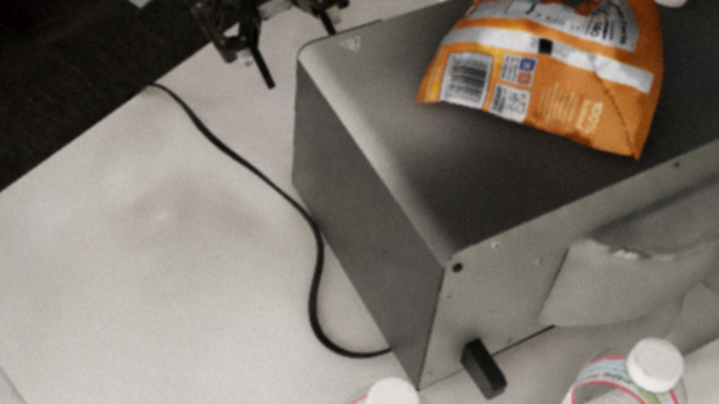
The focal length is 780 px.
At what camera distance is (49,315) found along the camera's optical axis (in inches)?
25.23

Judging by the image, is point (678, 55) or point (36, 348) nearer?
point (678, 55)

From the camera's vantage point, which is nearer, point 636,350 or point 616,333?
point 636,350

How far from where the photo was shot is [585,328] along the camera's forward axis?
65.0 centimetres

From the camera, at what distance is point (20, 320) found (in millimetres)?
638

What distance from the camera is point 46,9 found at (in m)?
1.33

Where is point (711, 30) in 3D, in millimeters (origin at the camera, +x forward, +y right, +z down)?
(574, 260, -126)

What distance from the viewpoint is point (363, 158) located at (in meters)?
0.51

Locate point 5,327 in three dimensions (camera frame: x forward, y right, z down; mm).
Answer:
(633, -289, 102)

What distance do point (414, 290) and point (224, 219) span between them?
10.18 inches

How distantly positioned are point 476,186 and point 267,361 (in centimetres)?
24.8

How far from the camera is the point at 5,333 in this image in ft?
2.07

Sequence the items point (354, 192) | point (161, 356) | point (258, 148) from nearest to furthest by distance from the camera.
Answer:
point (354, 192), point (161, 356), point (258, 148)

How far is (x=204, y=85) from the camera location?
81.6 centimetres

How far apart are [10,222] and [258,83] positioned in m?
0.28

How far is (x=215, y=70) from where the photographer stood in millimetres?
830

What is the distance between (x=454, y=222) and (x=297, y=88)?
19.2 centimetres
